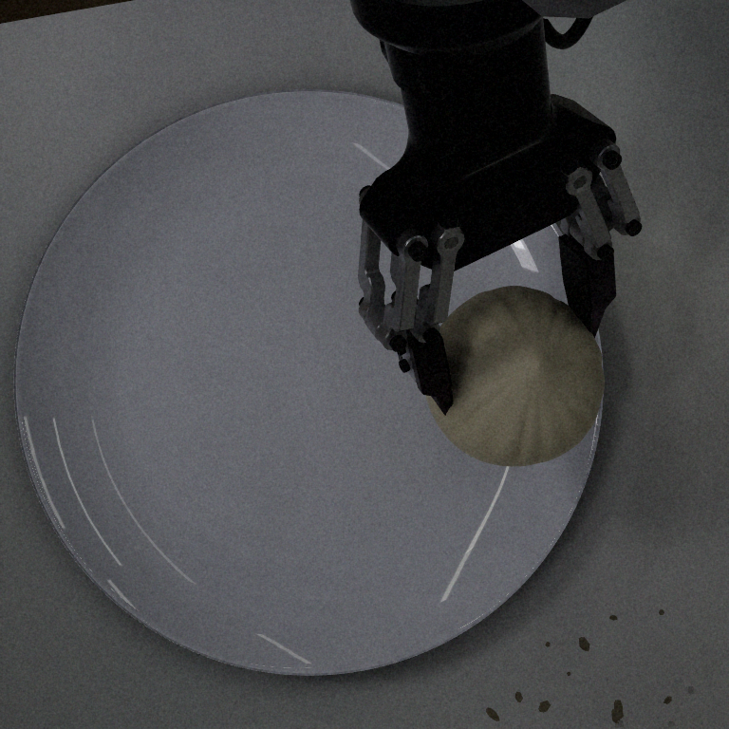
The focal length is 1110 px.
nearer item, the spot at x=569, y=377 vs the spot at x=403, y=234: spot at x=403, y=234
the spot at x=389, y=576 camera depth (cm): 59.1
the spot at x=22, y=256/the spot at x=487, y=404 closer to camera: spot at x=487, y=404
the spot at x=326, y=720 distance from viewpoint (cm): 58.8
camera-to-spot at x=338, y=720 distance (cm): 58.9
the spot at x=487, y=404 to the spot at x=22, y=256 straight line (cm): 29.1
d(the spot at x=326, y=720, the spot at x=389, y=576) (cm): 8.3
